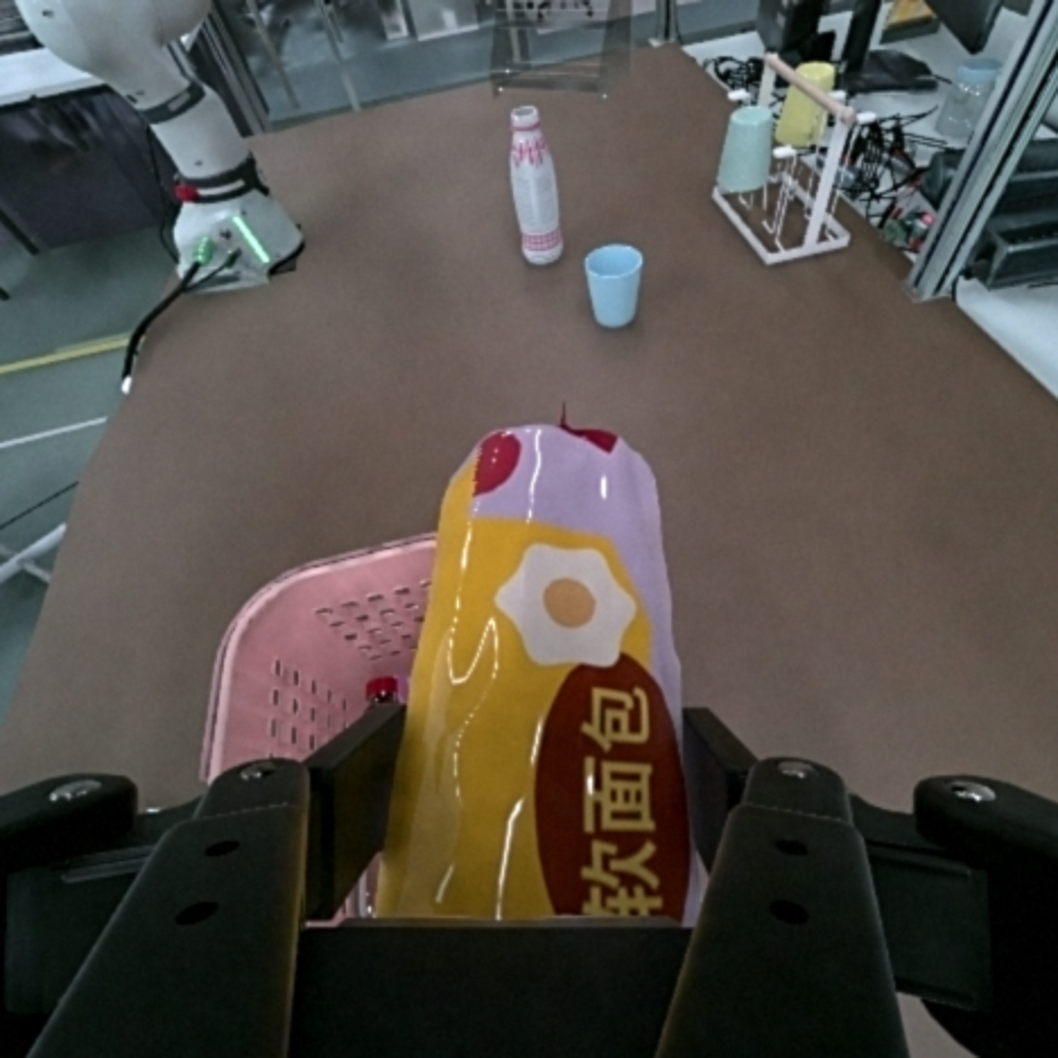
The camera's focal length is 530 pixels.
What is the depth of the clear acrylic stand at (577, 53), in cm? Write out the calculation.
Real span ≈ 33.0 cm
Edge pixels: (491, 53), (632, 53)
Span in the image = 632 - 491 = 141 px
Distance = focal length × real span / span in the image = 530 × 33.0 / 141 = 124.0 cm
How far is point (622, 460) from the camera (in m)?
0.130
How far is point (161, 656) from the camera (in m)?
0.557
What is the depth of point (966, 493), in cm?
56.3
